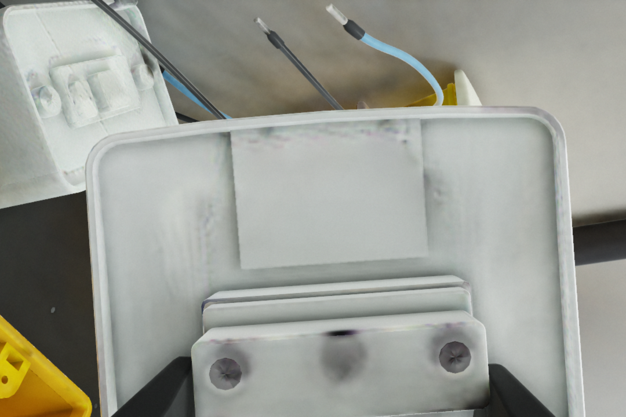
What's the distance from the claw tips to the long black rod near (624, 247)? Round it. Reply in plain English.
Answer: Close to 17 inches.
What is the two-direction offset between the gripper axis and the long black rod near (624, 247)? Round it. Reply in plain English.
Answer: Go 7 inches right and 8 inches down.
